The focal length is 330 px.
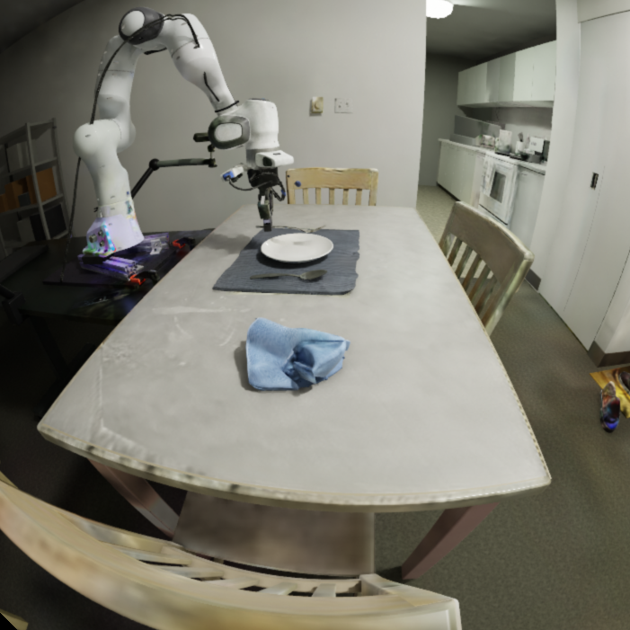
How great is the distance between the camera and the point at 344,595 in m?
0.727

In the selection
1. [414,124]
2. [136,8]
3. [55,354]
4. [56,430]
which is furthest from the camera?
[414,124]

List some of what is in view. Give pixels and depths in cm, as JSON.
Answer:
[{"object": "blue cloth", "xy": [270, 349], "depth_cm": 50.2}, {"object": "chair", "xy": [144, 590], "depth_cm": 13.7}, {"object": "white plate", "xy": [295, 251], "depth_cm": 86.7}]

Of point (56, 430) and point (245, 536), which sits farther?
point (245, 536)

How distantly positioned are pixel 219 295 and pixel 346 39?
6.148ft

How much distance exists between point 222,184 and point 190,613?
2.358m

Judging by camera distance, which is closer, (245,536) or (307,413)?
(307,413)

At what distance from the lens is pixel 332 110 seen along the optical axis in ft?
5.836

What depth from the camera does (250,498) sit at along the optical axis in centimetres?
33.9

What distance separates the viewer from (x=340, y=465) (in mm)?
366

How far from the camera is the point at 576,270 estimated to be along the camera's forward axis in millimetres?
1602

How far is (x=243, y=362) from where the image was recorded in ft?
1.725

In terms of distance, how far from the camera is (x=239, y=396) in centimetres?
46.3

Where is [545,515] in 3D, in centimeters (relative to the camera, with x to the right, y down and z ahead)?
(80.9, 76.2, 82.0)

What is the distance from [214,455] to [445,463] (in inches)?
11.33

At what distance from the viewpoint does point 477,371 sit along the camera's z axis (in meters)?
0.480

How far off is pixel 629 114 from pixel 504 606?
2253 mm

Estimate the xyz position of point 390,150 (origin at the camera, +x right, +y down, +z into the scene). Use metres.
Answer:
(0.480, -1.070, 1.888)
